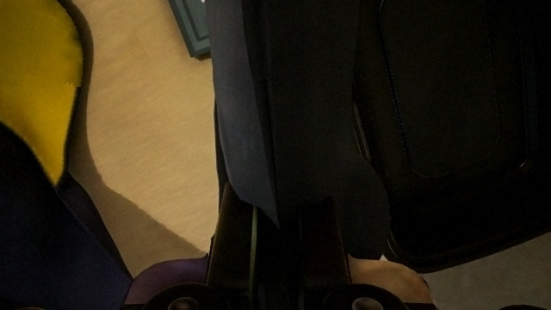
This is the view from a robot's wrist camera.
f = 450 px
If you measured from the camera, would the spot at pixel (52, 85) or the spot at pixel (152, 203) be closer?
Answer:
the spot at pixel (52, 85)
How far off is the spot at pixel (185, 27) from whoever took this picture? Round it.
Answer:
28cm
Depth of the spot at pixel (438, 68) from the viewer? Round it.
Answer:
28cm
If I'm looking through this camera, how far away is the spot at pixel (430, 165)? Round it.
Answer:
31cm
